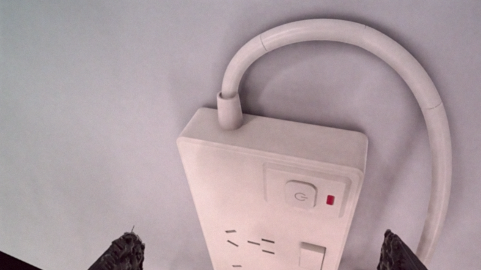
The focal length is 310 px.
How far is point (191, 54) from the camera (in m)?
0.143
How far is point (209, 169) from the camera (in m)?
0.151
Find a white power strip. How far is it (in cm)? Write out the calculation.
Position in the image: (292, 209)
Edges: (189, 185), (348, 232)
Span in pixels = sqrt((348 - 189)^2 + (232 - 185)^2) = 166 px
Real span: about 8.5 cm
Distance from the camera = focal length * real span / span in pixels = 310 * 8.5 / 166 = 15.9 cm
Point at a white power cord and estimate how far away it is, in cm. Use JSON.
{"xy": [440, 207], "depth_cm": 12.7}
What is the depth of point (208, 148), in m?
0.141
